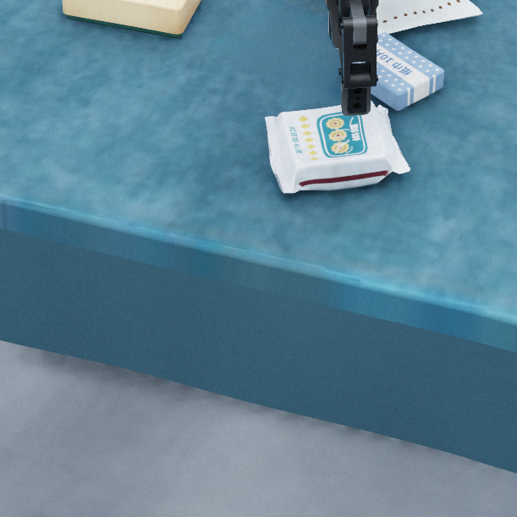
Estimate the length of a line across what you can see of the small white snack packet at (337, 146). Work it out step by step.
Real size ≈ 10.0 cm
Edges: (270, 155), (395, 140)
Size in the image = √((395 − 270)² + (155 − 140)²) = 126 px
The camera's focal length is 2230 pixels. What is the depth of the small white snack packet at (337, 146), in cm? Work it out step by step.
Depth = focal length × real size ÷ size in the image = 2230 × 10.0 ÷ 126 = 177.0 cm
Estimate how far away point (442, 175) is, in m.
1.782
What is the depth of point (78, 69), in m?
1.894
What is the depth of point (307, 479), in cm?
250.0
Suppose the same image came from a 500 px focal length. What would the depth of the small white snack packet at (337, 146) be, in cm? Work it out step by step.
Depth = focal length × real size ÷ size in the image = 500 × 10.0 ÷ 126 = 39.7 cm
